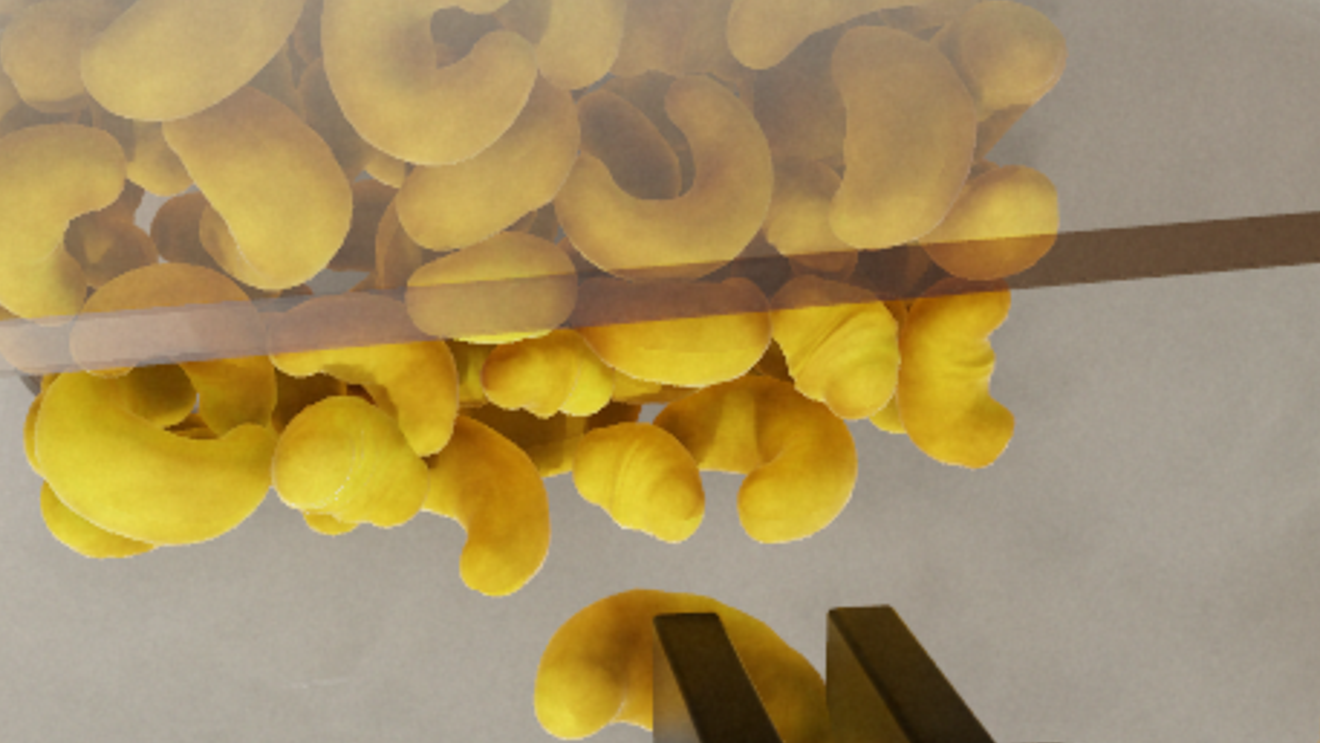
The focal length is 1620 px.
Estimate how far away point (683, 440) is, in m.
0.239
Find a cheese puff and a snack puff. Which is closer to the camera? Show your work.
Cheese puff: at (102, 426), depth ≈ 20.8 cm
Snack puff: at (648, 469), depth ≈ 23.1 cm
Depths: 20.8 < 23.1
Answer: cheese puff
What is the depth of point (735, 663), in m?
0.151
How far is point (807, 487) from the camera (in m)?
0.227
